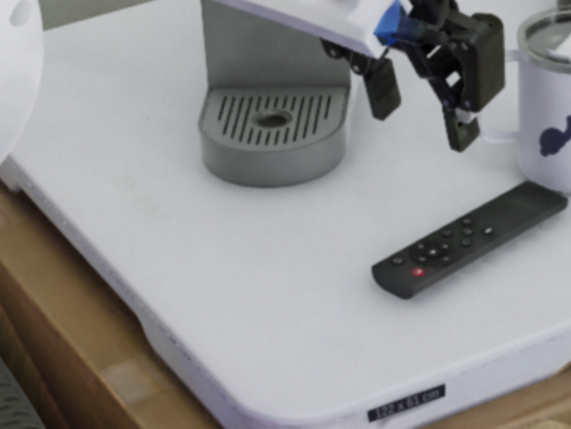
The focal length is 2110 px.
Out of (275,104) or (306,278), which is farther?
(275,104)

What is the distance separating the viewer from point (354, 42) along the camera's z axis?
1.131 m

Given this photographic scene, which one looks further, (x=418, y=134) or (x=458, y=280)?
(x=418, y=134)

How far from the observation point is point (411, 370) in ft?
4.225

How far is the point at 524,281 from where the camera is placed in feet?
4.479

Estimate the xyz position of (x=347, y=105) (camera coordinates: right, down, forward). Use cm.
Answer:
(4.5, -7.9, 152.8)

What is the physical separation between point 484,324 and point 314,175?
219 millimetres

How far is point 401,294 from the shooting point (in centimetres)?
135.2

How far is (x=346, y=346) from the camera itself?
131.4cm

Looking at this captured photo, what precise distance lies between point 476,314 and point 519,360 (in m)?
0.042

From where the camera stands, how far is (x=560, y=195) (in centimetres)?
142.8

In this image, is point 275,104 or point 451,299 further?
point 275,104

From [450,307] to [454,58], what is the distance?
173 millimetres

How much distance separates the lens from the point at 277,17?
1173mm

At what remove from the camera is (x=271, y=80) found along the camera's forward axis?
156.1 cm

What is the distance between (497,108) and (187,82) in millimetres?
246

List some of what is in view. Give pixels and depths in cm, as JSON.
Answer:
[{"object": "white mug", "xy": [570, 154], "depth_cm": 143.7}, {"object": "black remote control", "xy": [492, 226], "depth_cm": 139.9}]

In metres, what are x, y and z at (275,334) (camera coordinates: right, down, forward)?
(-0.006, 0.075, 1.331)
